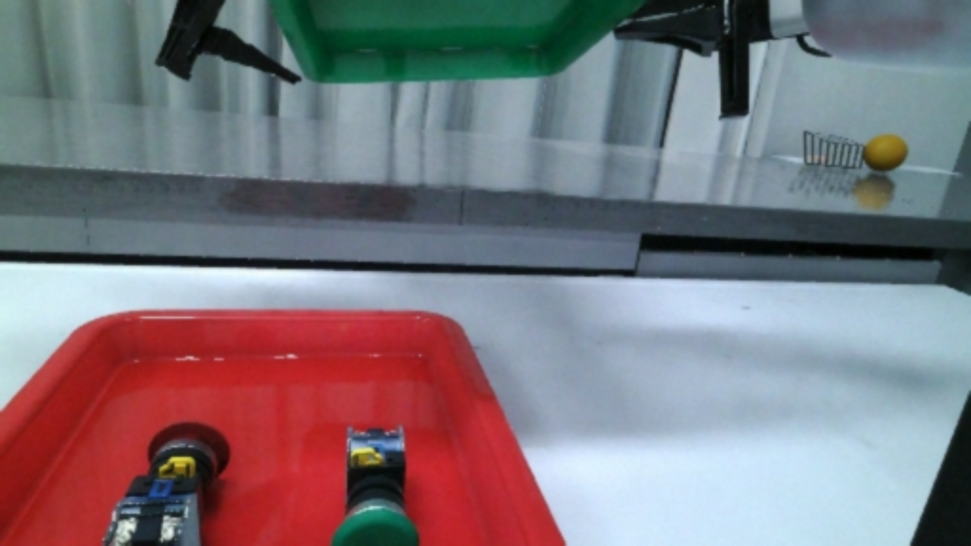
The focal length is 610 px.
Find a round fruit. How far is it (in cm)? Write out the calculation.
Pixel: (888, 158)
Edges: (885, 135), (885, 172)
Size in the image = 172 - 135 = 37 px
Physical size ~ 7.4 cm
Distance from the camera = focal length * physical size / size in the image = 610 * 7.4 / 37 = 122.0 cm
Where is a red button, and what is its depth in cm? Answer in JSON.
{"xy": [152, 514], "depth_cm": 24.3}
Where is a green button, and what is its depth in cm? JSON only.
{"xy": [359, 527], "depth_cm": 25.0}
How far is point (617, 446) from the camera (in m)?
0.385
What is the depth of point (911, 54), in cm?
4.3
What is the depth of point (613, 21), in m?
0.445
